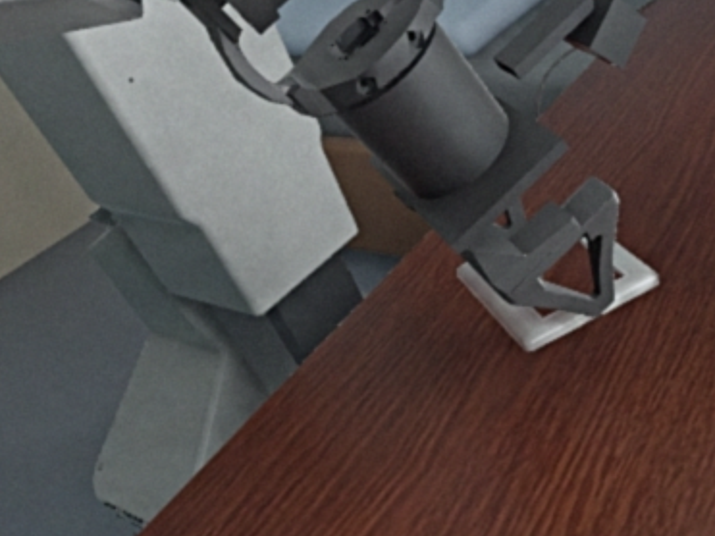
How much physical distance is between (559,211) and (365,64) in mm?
95

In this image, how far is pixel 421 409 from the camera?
0.425 meters

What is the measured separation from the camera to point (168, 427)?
105.8 centimetres

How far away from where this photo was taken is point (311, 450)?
1.424 ft

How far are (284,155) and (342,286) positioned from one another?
0.180 meters

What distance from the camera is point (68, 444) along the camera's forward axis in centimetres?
183.2

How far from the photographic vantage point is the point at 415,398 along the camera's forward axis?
1.429 feet

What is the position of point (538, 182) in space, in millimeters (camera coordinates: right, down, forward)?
(163, -77, 598)

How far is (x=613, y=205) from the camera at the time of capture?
0.282 metres

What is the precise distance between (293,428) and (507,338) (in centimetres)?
14.4

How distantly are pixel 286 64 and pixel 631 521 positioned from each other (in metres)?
0.597

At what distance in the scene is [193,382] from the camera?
1.057 m

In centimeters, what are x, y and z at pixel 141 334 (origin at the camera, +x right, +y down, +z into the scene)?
(-51.4, 19.0, 212.1)

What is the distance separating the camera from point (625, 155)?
23.09 inches

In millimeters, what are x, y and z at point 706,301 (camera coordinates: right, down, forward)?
(225, 20, 403)

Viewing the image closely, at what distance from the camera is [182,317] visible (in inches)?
40.80
